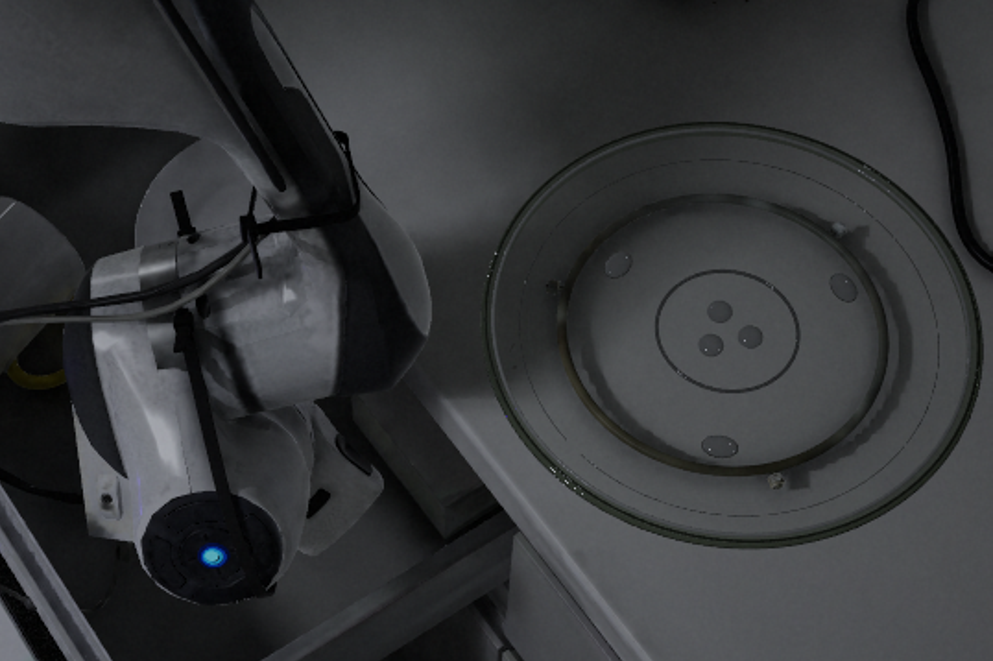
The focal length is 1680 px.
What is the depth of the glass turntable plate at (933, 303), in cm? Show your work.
Actual size: about 27.0 cm
Edge pixels: (479, 335), (981, 335)
Size in the image = 981 - 479 = 502 px
Depth = focal length * actual size / size in the image = 1680 * 27.0 / 502 = 90.4 cm
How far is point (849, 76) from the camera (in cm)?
100.4
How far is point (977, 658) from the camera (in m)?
0.843
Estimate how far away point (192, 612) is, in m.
1.076
